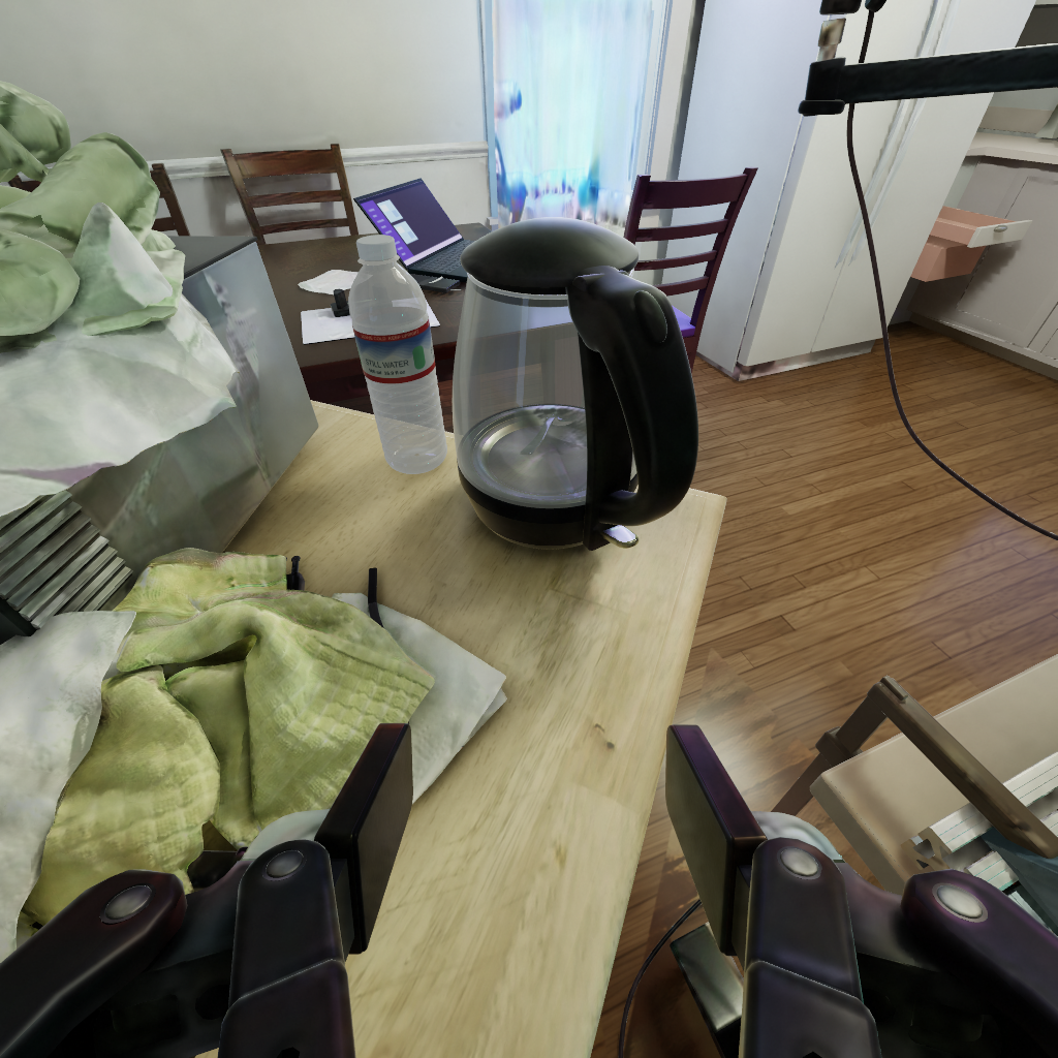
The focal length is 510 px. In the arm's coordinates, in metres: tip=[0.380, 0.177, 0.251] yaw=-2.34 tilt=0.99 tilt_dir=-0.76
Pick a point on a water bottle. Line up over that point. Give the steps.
Water bottle: pixel (381, 343)
Where the gripper would land: (540, 911)
Gap right in the picture: about -0.119 m
Gap up in the picture: about 0.347 m
Picture right, in the arm's axes = (cos(yaw), sin(yaw)) = (cos(-2.34), sin(-2.34)) = (-0.696, -0.718)
Picture up, in the arm's axes = (-sin(yaw), cos(yaw)) = (0.718, -0.696)
Move = gap right * picture right + gap up * picture up = -0.119 * (-0.696, -0.718) + 0.347 * (0.718, -0.696) = (0.332, -0.156) m
Goal = tip + move = (0.380, 0.177) + (0.332, -0.156) = (0.712, 0.021) m
Distance to move = sqrt(0.332^2 + (-0.156)^2) = 0.367 m
Lined up before moving (within 0.02 m)? 0.367 >= 0.02, so no
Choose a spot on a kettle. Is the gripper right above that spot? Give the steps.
Kettle: pixel (569, 303)
Where the gripper would land: (540, 911)
Gap right in the picture: about 0.023 m
Gap up in the picture: about 0.252 m
Picture right, in the arm's axes = (cos(yaw), sin(yaw)) = (cos(-2.34), sin(-2.34)) = (-0.696, -0.718)
Picture up, in the arm's axes = (-sin(yaw), cos(yaw)) = (0.718, -0.696)
Move = gap right * picture right + gap up * picture up = 0.023 * (-0.696, -0.718) + 0.252 * (0.718, -0.696) = (0.165, -0.192) m
Goal = tip + move = (0.380, 0.177) + (0.165, -0.192) = (0.545, -0.015) m
Distance to move = sqrt(0.165^2 + (-0.192)^2) = 0.253 m
Lined up (within 0.02 m)? 0.253 >= 0.02, so no
